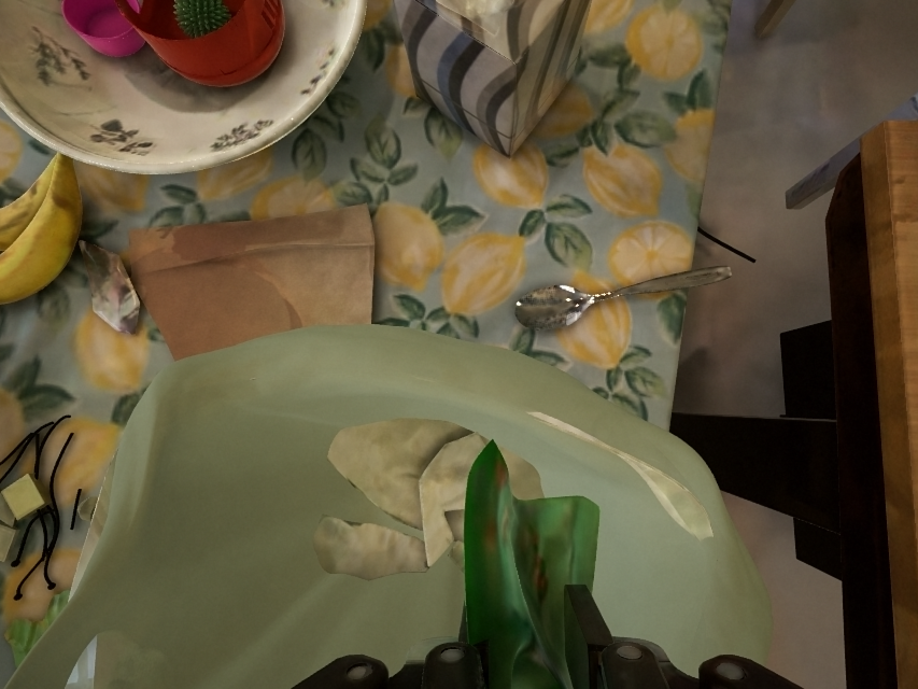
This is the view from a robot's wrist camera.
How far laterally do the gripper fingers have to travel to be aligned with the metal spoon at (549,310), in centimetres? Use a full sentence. Taken left-right from the claw, the metal spoon at (549,310) is located 4.0 centimetres to the right.
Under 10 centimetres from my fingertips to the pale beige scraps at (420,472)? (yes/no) No
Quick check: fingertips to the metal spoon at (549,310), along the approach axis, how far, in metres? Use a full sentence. Along the gripper's pointing direction, the metal spoon at (549,310) lies ahead of the fingertips by 0.289 metres.
